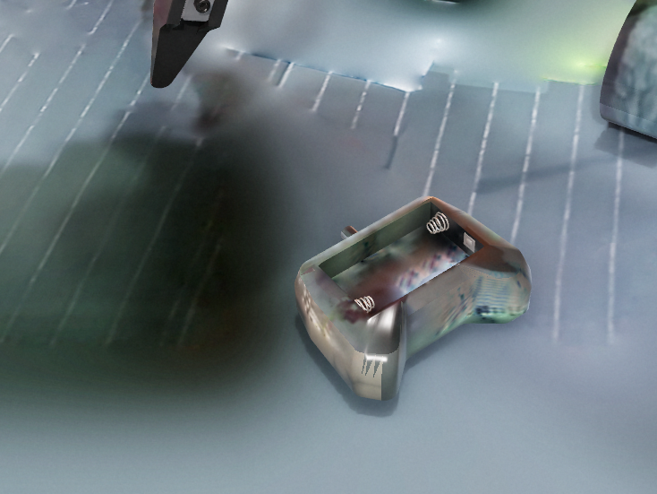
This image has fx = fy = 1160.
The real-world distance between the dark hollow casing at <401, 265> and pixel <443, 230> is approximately 2.2 cm.
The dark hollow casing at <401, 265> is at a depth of 44.1 cm.
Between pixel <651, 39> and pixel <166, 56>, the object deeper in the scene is pixel <651, 39>.
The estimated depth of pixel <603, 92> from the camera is 49.3 cm.
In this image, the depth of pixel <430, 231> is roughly 44.5 cm.
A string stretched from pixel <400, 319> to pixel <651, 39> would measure 16.9 cm.
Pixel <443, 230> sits 44.6 cm from the camera.
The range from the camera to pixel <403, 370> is 42.9 cm.
